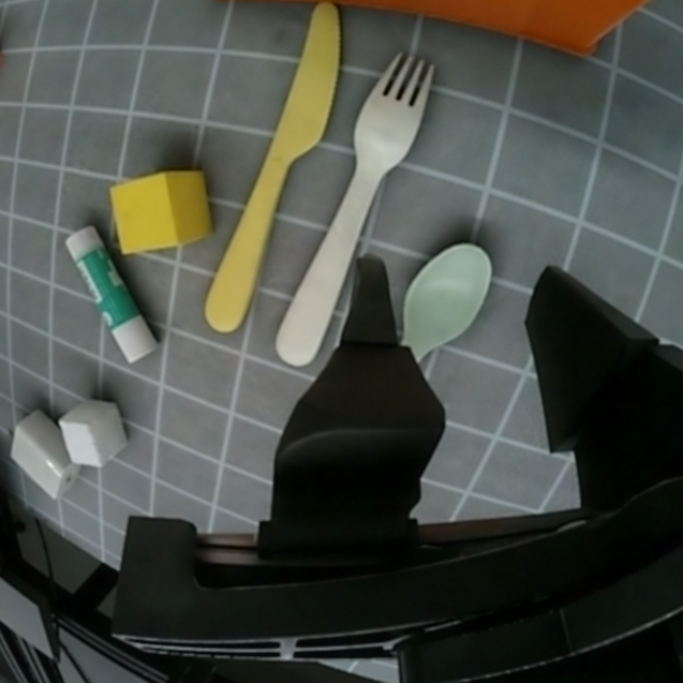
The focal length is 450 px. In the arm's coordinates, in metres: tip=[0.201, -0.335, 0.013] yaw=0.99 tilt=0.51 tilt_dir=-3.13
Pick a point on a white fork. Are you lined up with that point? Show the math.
White fork: pixel (386, 136)
Spot straight below the gripper: (444, 246)
Offset right in the picture: about -0.029 m
Offset up in the picture: about 0.047 m
Picture right, in the arm's axes = (cos(yaw), sin(yaw)) = (cos(0.99), sin(0.99)) = (0.549, 0.836)
Picture up, in the arm's axes = (-sin(yaw), cos(yaw)) = (-0.836, 0.549)
Move = offset right * picture right + offset up * picture up = -0.029 * (0.549, 0.836) + 0.047 * (-0.836, 0.549) = (-0.055, 0.002) m
New position = tip + move = (0.201, -0.335) + (-0.055, 0.002) = (0.146, -0.333) m
Length of the move = sqrt((-0.055)^2 + 0.002^2) = 0.055 m
Lined up (within 0.02 m)? 0.055 >= 0.02, so no
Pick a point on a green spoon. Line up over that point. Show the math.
Green spoon: pixel (458, 267)
Spot straight below the gripper: (444, 246)
Offset right in the picture: about 0.006 m
Offset up in the picture: about -0.008 m
Picture right, in the arm's axes = (cos(yaw), sin(yaw)) = (cos(0.99), sin(0.99)) = (0.549, 0.836)
Picture up, in the arm's axes = (-sin(yaw), cos(yaw)) = (-0.836, 0.549)
Move = offset right * picture right + offset up * picture up = 0.006 * (0.549, 0.836) + (-0.008) * (-0.836, 0.549) = (0.010, 0.001) m
New position = tip + move = (0.201, -0.335) + (0.010, 0.001) = (0.211, -0.334) m
Length of the move = sqrt(0.010^2 + 0.001^2) = 0.010 m
Lined up before the move (within 0.02 m)? 0.010 < 0.02, so yes
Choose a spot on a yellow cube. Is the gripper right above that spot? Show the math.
Yellow cube: pixel (173, 210)
Spot straight below the gripper: (444, 246)
Offset right in the picture: about -0.119 m
Offset up in the picture: about 0.012 m
Picture right, in the arm's axes = (cos(yaw), sin(yaw)) = (cos(0.99), sin(0.99)) = (0.549, 0.836)
Picture up, in the arm's axes = (-sin(yaw), cos(yaw)) = (-0.836, 0.549)
Move = offset right * picture right + offset up * picture up = -0.119 * (0.549, 0.836) + 0.012 * (-0.836, 0.549) = (-0.075, -0.093) m
New position = tip + move = (0.201, -0.335) + (-0.075, -0.093) = (0.126, -0.428) m
Length of the move = sqrt((-0.075)^2 + (-0.093)^2) = 0.119 m
Lined up (within 0.02 m)? 0.119 >= 0.02, so no
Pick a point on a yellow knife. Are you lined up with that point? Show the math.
Yellow knife: pixel (239, 257)
Spot straight below the gripper: (444, 246)
Offset right in the picture: about -0.097 m
Offset up in the picture: about -0.012 m
Picture right, in the arm's axes = (cos(yaw), sin(yaw)) = (cos(0.99), sin(0.99)) = (0.549, 0.836)
Picture up, in the arm's axes = (-sin(yaw), cos(yaw)) = (-0.836, 0.549)
Move = offset right * picture right + offset up * picture up = -0.097 * (0.549, 0.836) + (-0.012) * (-0.836, 0.549) = (-0.043, -0.088) m
New position = tip + move = (0.201, -0.335) + (-0.043, -0.088) = (0.158, -0.423) m
Length of the move = sqrt((-0.043)^2 + (-0.088)^2) = 0.098 m
Lined up (within 0.02 m)? 0.098 >= 0.02, so no
